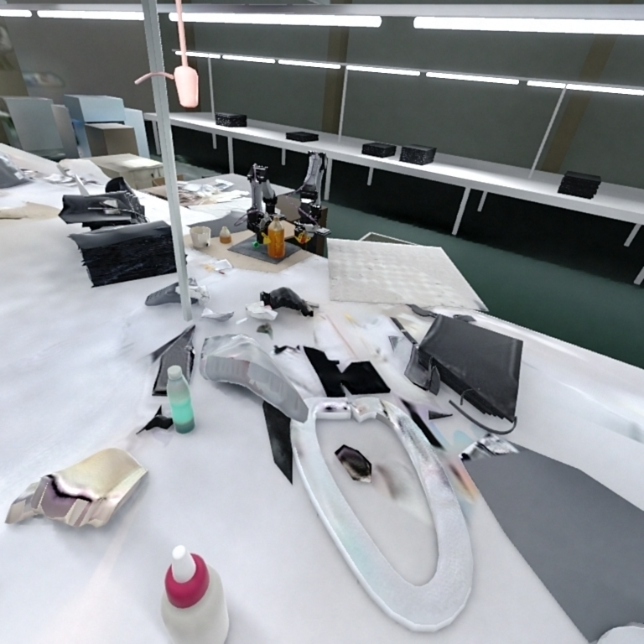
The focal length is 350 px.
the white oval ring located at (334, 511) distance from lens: 78.5 cm.
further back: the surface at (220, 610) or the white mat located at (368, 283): The white mat located at (368, 283).
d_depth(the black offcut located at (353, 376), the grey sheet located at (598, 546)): 38.2 cm.
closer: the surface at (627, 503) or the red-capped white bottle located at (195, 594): The red-capped white bottle located at (195, 594).
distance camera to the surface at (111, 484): 75.7 cm.
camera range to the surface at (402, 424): 101.4 cm.
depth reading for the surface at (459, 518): 80.5 cm.
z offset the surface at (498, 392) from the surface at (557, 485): 17.3 cm.
